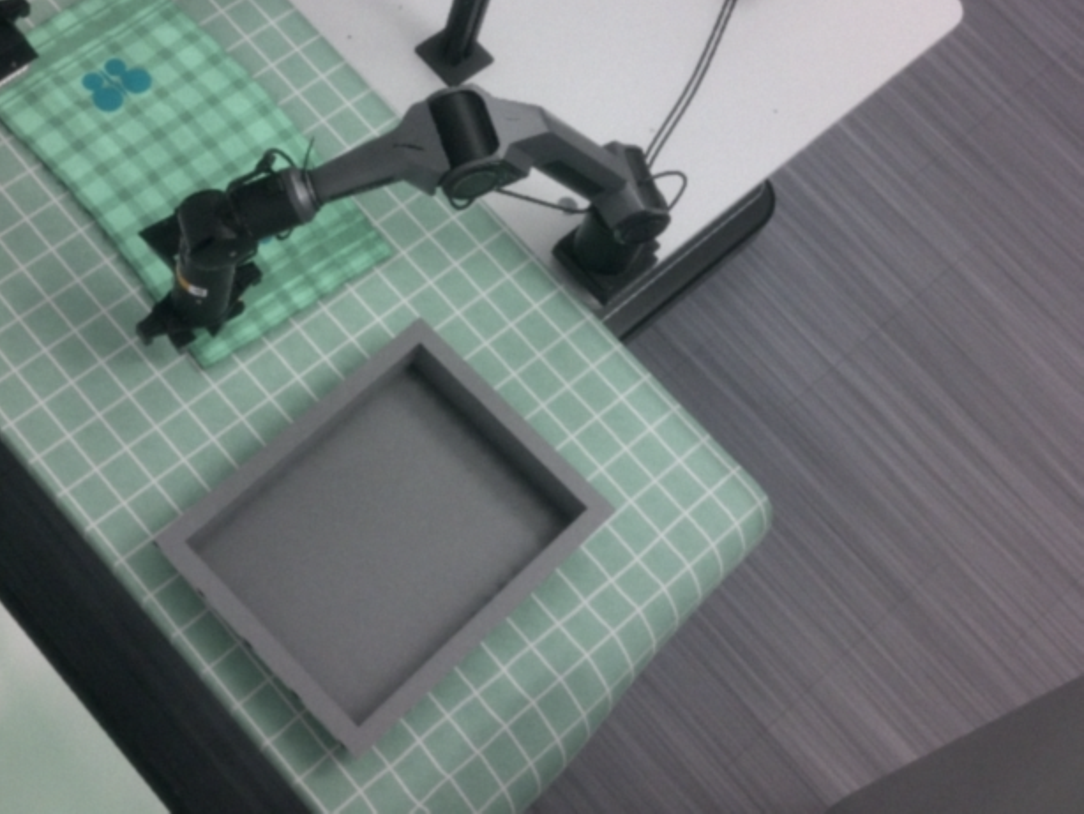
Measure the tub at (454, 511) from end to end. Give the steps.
True size ≈ 37.8 cm
Edge pixels: (254, 651), (513, 409)
Size in the image = √((513 − 254)² + (651 − 409)²) = 354 px
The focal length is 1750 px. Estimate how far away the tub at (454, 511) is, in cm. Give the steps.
Distance from the camera = focal length × true size / size in the image = 1750 × 37.8 / 354 = 186.9 cm
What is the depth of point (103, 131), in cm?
199.7
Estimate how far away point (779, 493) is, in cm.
276.4
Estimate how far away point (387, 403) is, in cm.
190.3
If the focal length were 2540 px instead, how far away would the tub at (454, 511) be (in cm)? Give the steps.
Distance from the camera = focal length × true size / size in the image = 2540 × 37.8 / 354 = 271.2 cm
